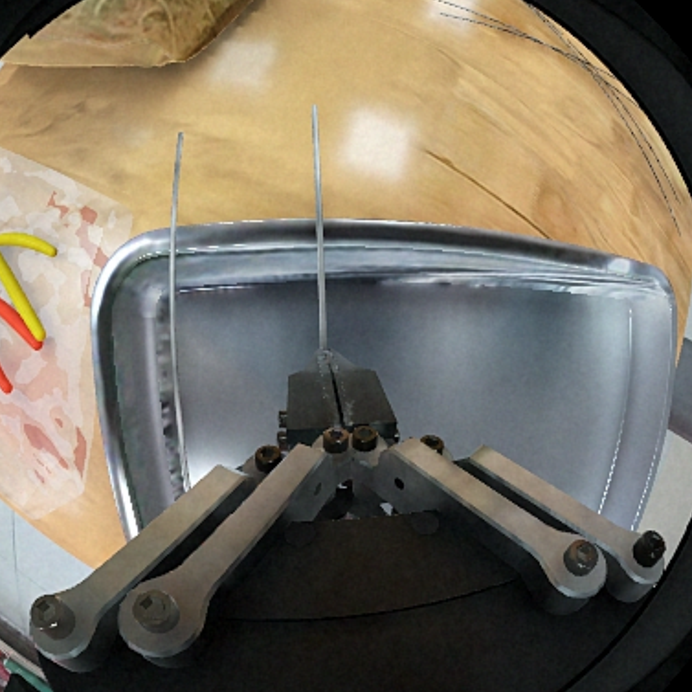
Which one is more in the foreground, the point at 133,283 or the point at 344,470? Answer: the point at 344,470
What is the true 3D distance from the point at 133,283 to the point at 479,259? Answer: 6.8 inches
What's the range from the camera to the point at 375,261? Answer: 6.3 inches
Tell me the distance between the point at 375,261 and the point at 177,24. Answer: 7.4 inches
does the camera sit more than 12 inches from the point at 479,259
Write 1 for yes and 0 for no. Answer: 0
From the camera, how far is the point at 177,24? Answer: 4.5 inches
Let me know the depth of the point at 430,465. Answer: 2.0 inches
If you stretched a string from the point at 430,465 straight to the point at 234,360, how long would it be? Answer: 5.8 inches
